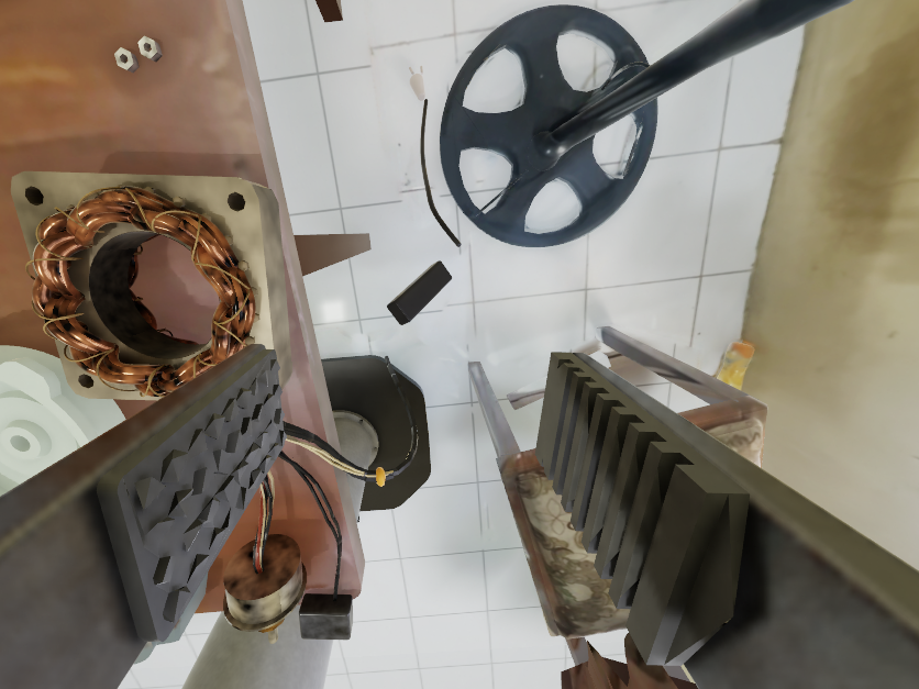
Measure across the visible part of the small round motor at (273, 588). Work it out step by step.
Physical span ≈ 4.8 cm
Edges: (227, 565), (299, 601)
Span in pixels = sqrt((299 - 227)^2 + (601 - 565)^2) = 80 px
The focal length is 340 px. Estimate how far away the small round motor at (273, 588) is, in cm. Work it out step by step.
Distance from the camera = focal length * physical span / span in pixels = 340 * 4.8 / 80 = 20.4 cm
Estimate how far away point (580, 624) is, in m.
0.610
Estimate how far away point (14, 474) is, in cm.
19.5
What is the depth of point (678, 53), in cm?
36.5
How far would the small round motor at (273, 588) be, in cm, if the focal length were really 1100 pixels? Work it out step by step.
Distance from the camera = focal length * physical span / span in pixels = 1100 * 4.8 / 80 = 66.0 cm
